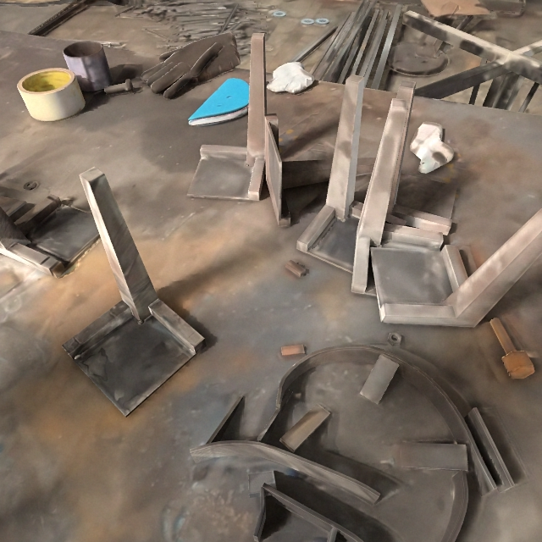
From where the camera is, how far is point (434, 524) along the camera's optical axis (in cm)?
36.8

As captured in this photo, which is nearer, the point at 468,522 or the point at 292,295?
the point at 468,522

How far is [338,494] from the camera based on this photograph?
15.11 inches

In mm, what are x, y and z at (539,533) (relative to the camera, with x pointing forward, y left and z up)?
(363, -230, -225)

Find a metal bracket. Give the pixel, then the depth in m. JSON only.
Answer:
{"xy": [134, 346], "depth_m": 0.479}

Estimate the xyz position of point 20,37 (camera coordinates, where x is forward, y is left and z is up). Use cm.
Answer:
(103.7, 61.5, 57.3)

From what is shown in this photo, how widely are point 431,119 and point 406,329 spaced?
46.9 centimetres

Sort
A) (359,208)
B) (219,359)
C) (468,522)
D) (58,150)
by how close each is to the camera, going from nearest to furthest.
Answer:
(468,522)
(219,359)
(359,208)
(58,150)

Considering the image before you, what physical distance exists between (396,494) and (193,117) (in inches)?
26.27

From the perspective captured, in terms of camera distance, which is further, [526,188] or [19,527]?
[526,188]

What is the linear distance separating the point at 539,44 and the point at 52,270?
3.842ft

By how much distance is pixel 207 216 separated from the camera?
62.1 cm

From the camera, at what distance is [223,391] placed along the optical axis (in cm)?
44.8

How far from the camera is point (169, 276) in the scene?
21.62 inches

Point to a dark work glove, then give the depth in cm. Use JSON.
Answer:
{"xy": [215, 61], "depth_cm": 89.1}

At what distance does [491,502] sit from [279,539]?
19.2 centimetres

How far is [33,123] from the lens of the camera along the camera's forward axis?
789mm

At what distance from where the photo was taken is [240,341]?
1.595ft

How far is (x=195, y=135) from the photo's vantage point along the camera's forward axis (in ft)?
2.48
